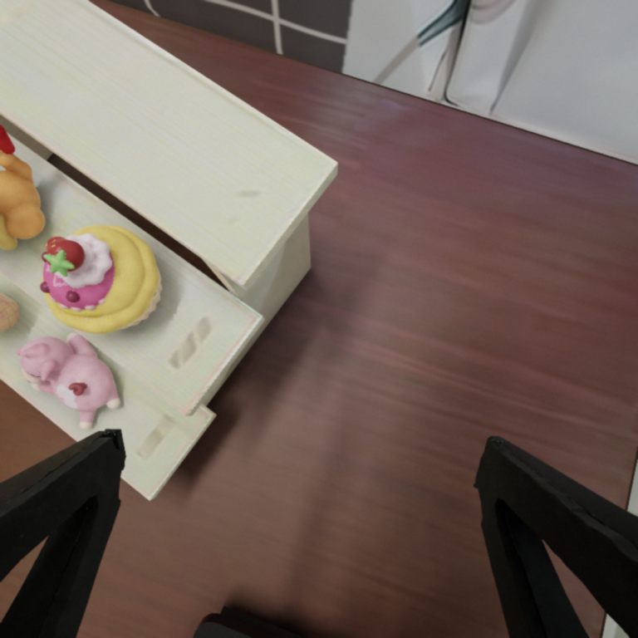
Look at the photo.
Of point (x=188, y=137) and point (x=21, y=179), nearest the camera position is point (x=188, y=137).
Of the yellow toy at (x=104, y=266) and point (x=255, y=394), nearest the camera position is the yellow toy at (x=104, y=266).
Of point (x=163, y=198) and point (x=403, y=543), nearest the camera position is point (x=163, y=198).
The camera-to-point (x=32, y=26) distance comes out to 0.183 meters.
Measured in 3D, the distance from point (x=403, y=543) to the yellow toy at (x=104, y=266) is 0.273 meters.
